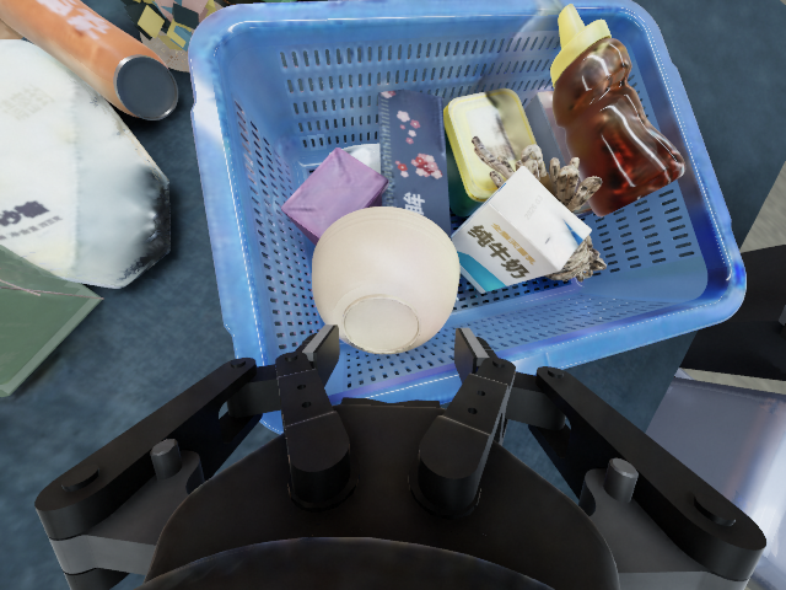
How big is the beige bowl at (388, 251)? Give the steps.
Physical size: about 10.0 cm
Opposite edges: (311, 280), (459, 280)
Size in the image = 459 - 311 = 148 px
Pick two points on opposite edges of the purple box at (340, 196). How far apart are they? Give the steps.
Physical size: about 7.3 cm
Opposite edges: (304, 235), (368, 166)
Size in the image = sqrt((368 - 304)^2 + (235 - 166)^2) = 94 px
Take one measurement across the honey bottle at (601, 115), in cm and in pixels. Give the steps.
Physical size: about 10.7 cm
Opposite edges: (573, 61), (644, 196)
Size in the image = sqrt((644 - 573)^2 + (196 - 61)^2) = 153 px
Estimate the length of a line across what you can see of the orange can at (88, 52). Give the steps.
Physical size: about 4.9 cm
Opposite edges: (74, 72), (110, 23)
Size in the image = sqrt((110 - 74)^2 + (72 - 23)^2) = 61 px
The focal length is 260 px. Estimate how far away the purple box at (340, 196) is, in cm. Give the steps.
Distance = focal length * physical size / size in the image = 260 * 7.3 / 94 = 20.2 cm
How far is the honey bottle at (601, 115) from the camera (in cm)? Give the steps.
Distance = focal length * physical size / size in the image = 260 * 10.7 / 153 = 18.2 cm
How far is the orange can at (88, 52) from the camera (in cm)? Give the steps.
Distance = focal length * physical size / size in the image = 260 * 4.9 / 61 = 20.9 cm
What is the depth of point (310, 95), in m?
0.208
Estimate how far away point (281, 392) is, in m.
0.075
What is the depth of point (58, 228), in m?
0.202
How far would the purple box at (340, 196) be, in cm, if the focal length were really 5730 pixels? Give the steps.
Distance = focal length * physical size / size in the image = 5730 * 7.3 / 94 = 445.0 cm
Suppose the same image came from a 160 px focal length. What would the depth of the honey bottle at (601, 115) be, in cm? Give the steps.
Distance = focal length * physical size / size in the image = 160 * 10.7 / 153 = 11.2 cm
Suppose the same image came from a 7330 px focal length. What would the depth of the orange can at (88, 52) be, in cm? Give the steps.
Distance = focal length * physical size / size in the image = 7330 * 4.9 / 61 = 588.8 cm
